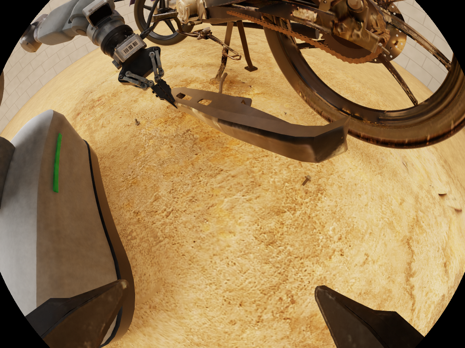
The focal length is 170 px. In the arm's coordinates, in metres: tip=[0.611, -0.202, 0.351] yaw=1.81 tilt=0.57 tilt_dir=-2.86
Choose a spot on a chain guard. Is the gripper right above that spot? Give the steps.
Chain guard: pixel (270, 130)
Going straight down, the gripper lands at: (233, 273)
Offset right in the picture: about 0.028 m
Offset up in the picture: about 0.085 m
Picture right, in the arm's axes = (cos(yaw), sin(yaw)) = (cos(1.81), sin(1.81)) = (-0.237, 0.972)
Picture up, in the arm's axes = (-sin(yaw), cos(yaw)) = (-0.972, -0.237)
Move = offset right * picture right + offset up * picture up = 0.028 * (-0.237, 0.972) + 0.085 * (-0.972, -0.237) = (-0.089, 0.007) m
Target = tip + move = (0.611, -0.202) + (-0.089, 0.007) = (0.522, -0.195) m
Distance to move = sqrt((-0.089)^2 + 0.007^2) = 0.089 m
Lined up (within 0.02 m)? 0.089 >= 0.02, so no
